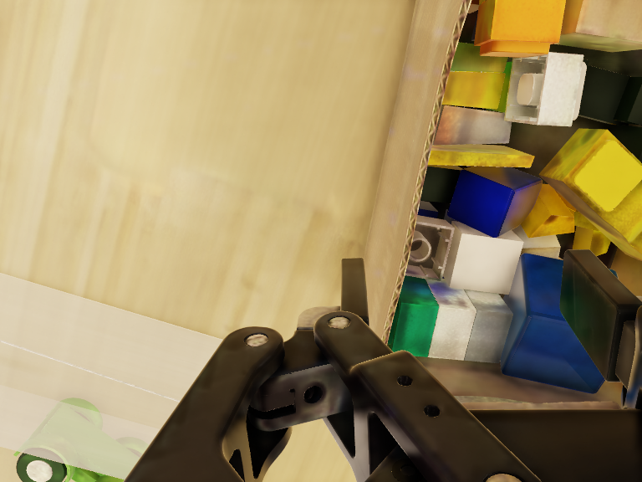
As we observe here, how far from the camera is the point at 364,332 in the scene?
0.116m

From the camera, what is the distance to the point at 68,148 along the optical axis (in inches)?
12.44

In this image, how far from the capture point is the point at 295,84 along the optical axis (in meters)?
0.307

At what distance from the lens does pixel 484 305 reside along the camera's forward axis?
276 millimetres

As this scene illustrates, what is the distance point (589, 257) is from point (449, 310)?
12.2cm

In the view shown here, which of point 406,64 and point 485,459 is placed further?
point 406,64

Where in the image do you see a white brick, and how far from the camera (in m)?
(540, 89), 0.249 m

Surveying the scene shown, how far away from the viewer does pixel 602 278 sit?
5.49 inches

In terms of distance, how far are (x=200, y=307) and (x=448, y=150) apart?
7.31 inches

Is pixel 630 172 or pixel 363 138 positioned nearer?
pixel 630 172

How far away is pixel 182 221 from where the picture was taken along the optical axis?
330 mm

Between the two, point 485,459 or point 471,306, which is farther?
point 471,306

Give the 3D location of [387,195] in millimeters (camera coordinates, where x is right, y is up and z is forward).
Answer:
(36, 25, 287)

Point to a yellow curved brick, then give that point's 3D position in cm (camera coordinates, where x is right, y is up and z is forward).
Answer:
[612,187], at (14.2, 2.6, 25.8)

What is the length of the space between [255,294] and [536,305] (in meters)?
0.172

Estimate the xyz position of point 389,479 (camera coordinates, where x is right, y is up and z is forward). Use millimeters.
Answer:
(10, -37, 82)

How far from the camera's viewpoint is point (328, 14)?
0.297m

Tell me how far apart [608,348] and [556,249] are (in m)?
0.176

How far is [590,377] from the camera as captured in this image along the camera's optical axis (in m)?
0.265
